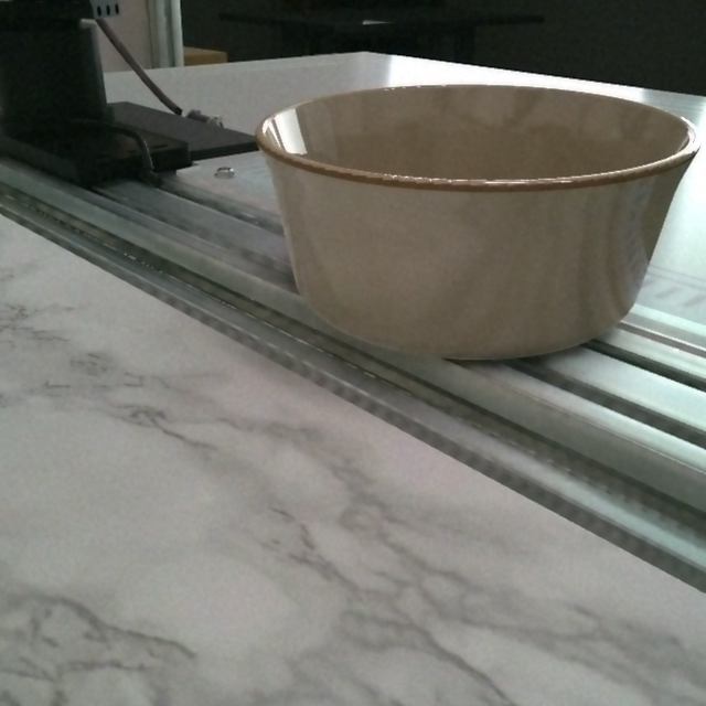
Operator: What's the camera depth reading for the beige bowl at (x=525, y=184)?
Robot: 20.7 cm
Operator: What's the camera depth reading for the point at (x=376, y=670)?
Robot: 14.1 cm
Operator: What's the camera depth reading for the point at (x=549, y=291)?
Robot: 23.1 cm
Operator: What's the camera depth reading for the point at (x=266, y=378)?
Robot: 23.7 cm
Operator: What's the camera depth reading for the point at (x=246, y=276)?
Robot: 31.7 cm
